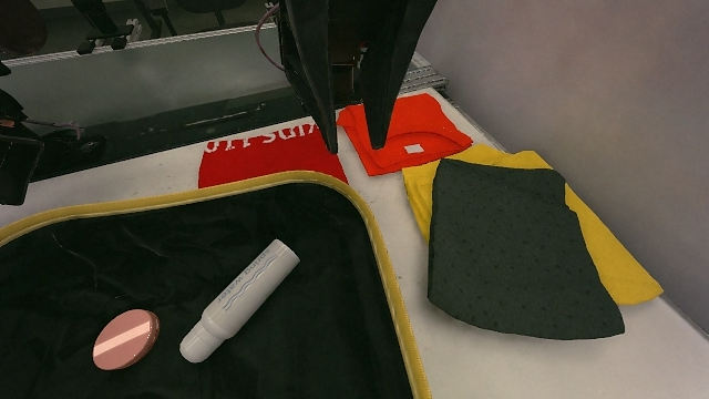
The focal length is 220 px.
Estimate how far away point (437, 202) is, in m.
0.328
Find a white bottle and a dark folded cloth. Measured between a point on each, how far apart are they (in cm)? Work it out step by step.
White bottle: pixel (224, 321), depth ≈ 23.3 cm
Dark folded cloth: pixel (494, 233), depth ≈ 30.8 cm
Offset in the image plane ≈ 34.0 cm
Depth offset = 30.8 - 23.3 = 7.5 cm
Distance = sqrt(offset in the image plane^2 + depth offset^2) = sqrt(34.0^2 + 7.5^2) = 34.8 cm
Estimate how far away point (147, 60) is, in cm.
66.0
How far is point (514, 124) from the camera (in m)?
0.472
